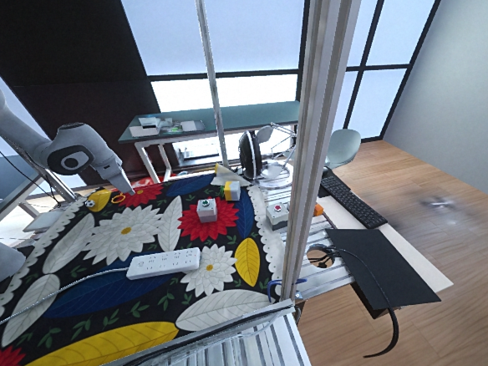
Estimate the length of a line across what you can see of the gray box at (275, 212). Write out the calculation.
Actual size ≈ 10.6 cm
Endpoints: (273, 204), (281, 228)
Apparent size = √((281 - 273)² + (228 - 204)²) = 25 px
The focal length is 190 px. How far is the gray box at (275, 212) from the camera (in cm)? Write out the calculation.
Depth = focal length × actual size / apparent size = 190 × 10.6 / 25 = 80.6 cm
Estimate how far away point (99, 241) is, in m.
0.745
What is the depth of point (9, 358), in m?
0.472
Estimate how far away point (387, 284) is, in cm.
58.6
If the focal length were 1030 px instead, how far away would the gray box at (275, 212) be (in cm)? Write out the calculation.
Depth = focal length × actual size / apparent size = 1030 × 10.6 / 25 = 436.7 cm
